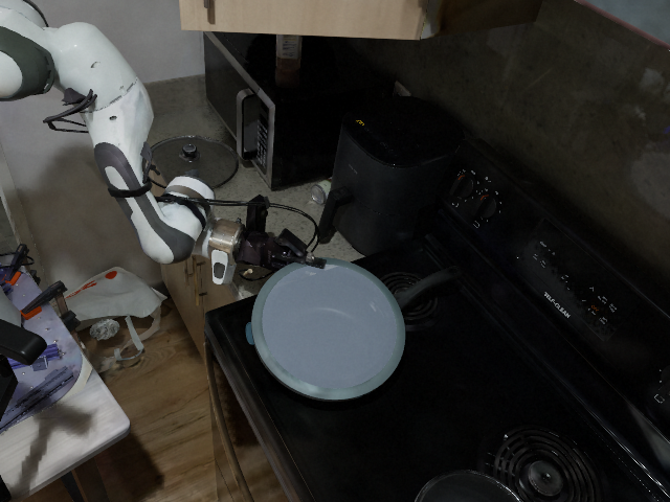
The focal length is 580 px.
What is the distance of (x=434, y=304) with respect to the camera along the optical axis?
1.268 meters

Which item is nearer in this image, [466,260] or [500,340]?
[500,340]

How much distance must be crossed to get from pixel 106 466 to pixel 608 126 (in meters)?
1.733

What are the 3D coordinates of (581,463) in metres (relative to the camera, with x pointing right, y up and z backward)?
(0.440, -0.381, -1.036)

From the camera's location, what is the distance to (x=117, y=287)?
2.051m

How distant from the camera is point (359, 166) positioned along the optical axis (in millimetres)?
1309

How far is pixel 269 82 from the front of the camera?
4.779 ft

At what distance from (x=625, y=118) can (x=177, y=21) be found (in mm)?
1227

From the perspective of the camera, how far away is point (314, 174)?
1.600 metres

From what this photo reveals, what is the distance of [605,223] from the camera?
1.119 metres

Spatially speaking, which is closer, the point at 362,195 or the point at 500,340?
the point at 500,340

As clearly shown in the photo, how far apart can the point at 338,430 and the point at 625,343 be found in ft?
1.710

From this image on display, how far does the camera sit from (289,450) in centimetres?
100.8

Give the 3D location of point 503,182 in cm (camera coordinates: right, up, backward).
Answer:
(33.9, 13.8, -117.0)

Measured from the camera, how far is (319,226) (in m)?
1.416

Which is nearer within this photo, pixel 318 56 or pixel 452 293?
pixel 452 293

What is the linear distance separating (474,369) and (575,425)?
0.687 feet
